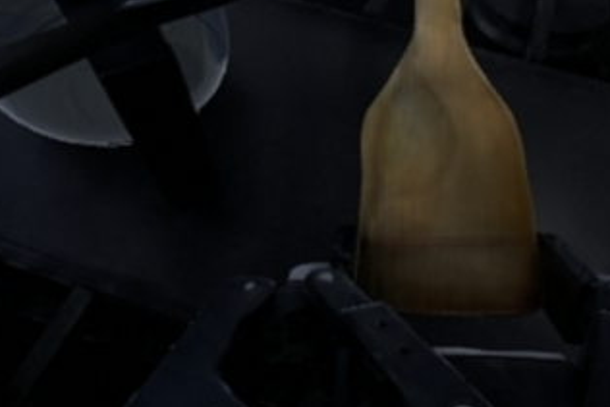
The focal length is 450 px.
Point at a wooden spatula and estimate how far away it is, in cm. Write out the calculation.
Position in the image: (468, 143)
Opposite edges: (363, 131), (517, 131)
Apparent size = 517 - 363 = 154 px
Real size ~ 5.9 cm
Distance from the camera = focal length * real size / apparent size = 450 * 5.9 / 154 = 17.2 cm
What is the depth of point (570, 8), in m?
0.37
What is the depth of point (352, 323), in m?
0.09
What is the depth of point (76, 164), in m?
0.24
